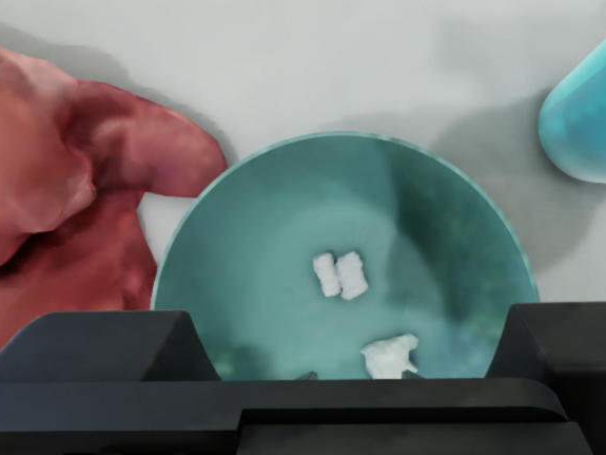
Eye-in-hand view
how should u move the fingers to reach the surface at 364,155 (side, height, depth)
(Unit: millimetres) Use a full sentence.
The three-part move needed to put the fingertips on the surface at 364,155 is 2mm to the right, 52mm up and 90mm forward.

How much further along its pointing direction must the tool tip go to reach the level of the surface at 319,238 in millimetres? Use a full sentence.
Along where the gripper points, the separation between its tips and the surface at 319,238 is 104mm.

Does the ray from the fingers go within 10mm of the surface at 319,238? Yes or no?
No.

